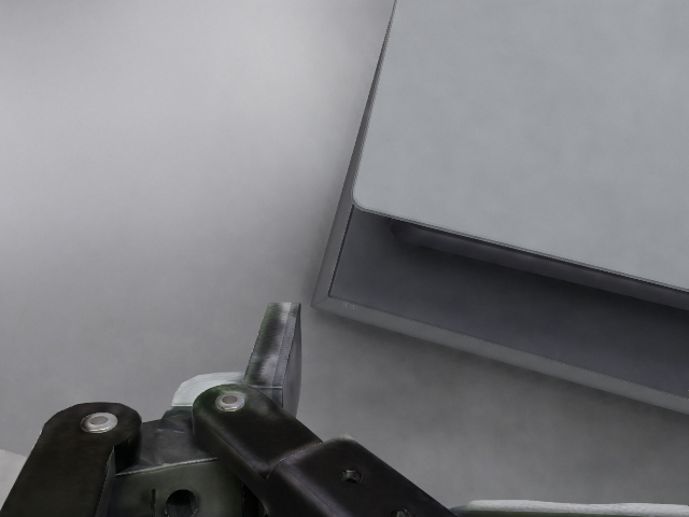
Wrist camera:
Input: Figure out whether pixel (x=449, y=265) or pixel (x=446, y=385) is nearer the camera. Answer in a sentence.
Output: Pixel (x=449, y=265) is closer to the camera.
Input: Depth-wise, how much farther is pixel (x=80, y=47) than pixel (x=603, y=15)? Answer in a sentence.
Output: My estimate is 11.6 centimeters.
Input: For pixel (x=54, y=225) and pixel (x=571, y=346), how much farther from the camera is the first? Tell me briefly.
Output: 7.0 centimeters behind.
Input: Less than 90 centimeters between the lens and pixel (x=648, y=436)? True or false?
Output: True.
